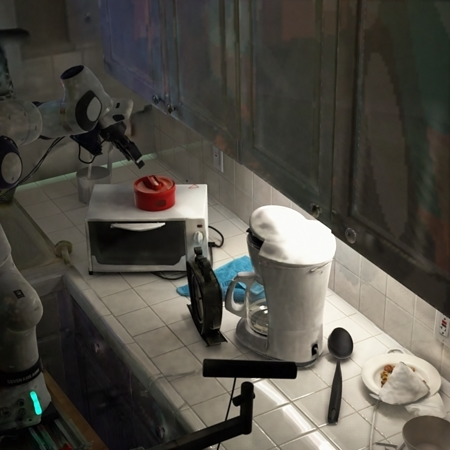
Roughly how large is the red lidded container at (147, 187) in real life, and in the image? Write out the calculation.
Physical size ≈ 11.9 cm
Edge pixels: (134, 193), (175, 193)
Size in pixels = 175 − 134 = 41 px
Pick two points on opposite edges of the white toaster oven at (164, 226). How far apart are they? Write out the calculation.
Physical size ≈ 35.5 cm
Edge pixels: (85, 230), (208, 225)
Size in pixels = √((208 − 85)² + (230 − 225)²) = 123 px
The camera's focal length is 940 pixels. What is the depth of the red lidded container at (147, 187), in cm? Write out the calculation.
Distance from the camera = focal length × physical size / size in pixels = 940 × 11.9 / 41 = 272.8 cm
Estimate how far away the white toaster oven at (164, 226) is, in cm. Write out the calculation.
Distance from the camera = focal length × physical size / size in pixels = 940 × 35.5 / 123 = 271.3 cm
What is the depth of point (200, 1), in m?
2.256
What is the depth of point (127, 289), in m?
2.708
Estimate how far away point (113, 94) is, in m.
3.362
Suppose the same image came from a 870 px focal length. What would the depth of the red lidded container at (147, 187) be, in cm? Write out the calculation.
Distance from the camera = focal length × physical size / size in pixels = 870 × 11.9 / 41 = 252.5 cm
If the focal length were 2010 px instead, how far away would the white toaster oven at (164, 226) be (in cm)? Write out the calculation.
Distance from the camera = focal length × physical size / size in pixels = 2010 × 35.5 / 123 = 580.1 cm
